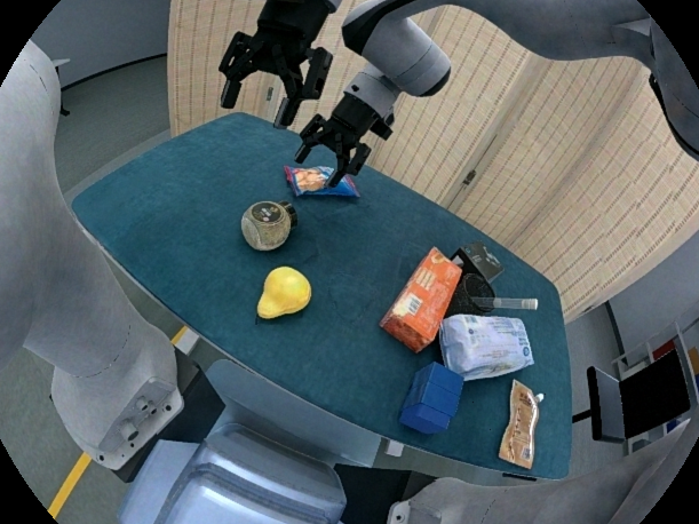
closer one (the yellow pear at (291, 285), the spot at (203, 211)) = yellow pear at (291, 285)
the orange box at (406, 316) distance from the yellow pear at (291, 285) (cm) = 19.7
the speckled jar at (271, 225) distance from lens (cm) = 45.4
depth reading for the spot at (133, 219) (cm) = 42.9
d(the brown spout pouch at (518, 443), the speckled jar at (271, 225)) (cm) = 63.0
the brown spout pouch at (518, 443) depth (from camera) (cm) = 36.7
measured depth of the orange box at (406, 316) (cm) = 43.8
